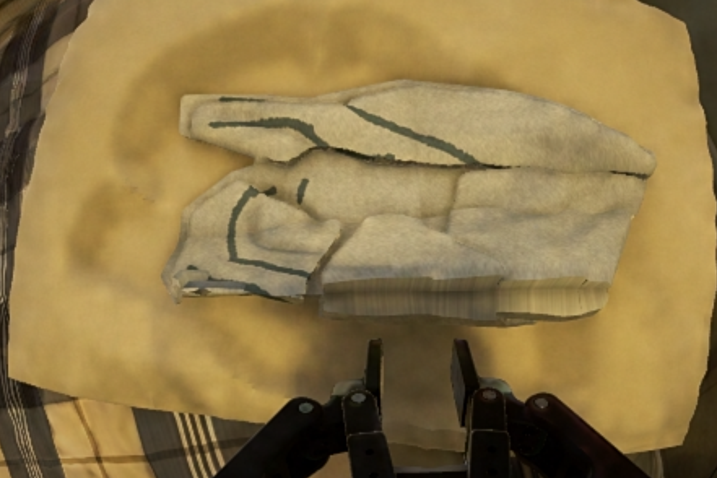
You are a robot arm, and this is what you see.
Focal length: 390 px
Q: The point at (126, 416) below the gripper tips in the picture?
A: yes
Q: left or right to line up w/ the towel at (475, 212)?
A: right
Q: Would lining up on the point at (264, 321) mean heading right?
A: no
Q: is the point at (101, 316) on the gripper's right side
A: no
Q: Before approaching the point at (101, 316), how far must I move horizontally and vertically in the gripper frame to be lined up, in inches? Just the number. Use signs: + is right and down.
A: [-10, 1]
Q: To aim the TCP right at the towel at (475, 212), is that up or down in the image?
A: up
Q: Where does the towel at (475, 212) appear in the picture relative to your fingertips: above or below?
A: above
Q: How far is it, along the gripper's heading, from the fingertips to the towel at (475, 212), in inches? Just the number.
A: 4
